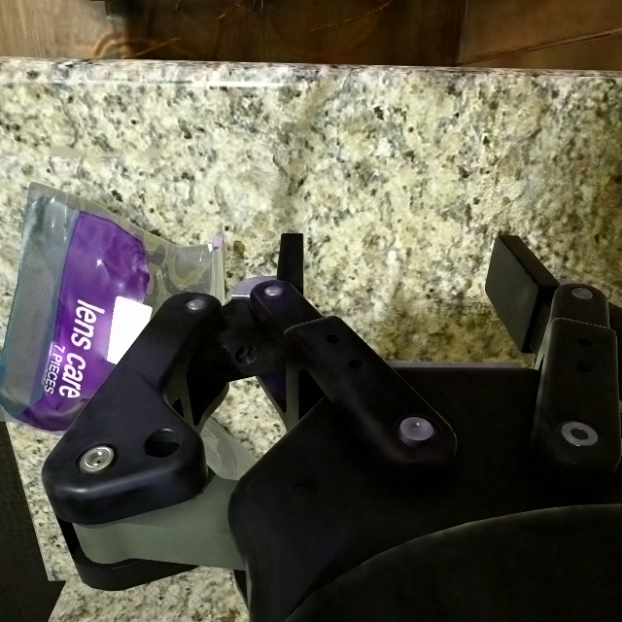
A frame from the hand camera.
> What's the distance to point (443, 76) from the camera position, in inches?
13.6 in.
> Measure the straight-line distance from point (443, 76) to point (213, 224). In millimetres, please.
196 mm.
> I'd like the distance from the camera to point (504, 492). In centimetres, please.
7.4 cm.
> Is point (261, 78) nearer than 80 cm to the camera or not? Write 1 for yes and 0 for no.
1
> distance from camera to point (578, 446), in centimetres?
7.4 cm.
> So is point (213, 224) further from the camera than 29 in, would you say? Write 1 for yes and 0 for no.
0
